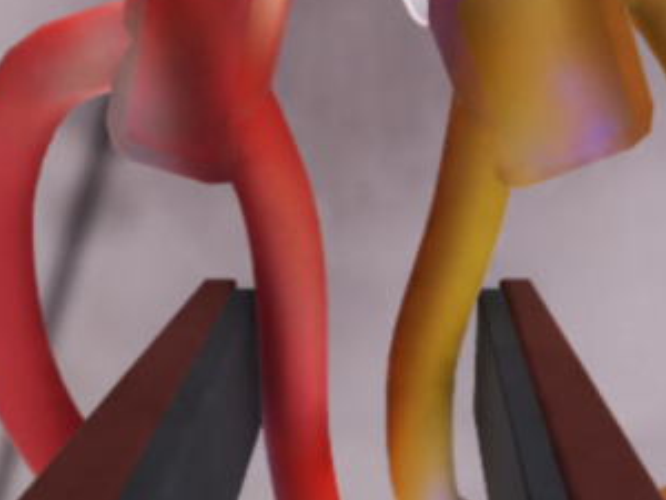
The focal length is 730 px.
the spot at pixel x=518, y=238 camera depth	15.2 centimetres
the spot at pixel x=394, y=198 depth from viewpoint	15.1 centimetres
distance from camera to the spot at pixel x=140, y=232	16.1 centimetres
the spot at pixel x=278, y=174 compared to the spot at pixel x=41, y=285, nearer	The spot at pixel x=278, y=174
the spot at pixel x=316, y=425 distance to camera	9.8 centimetres
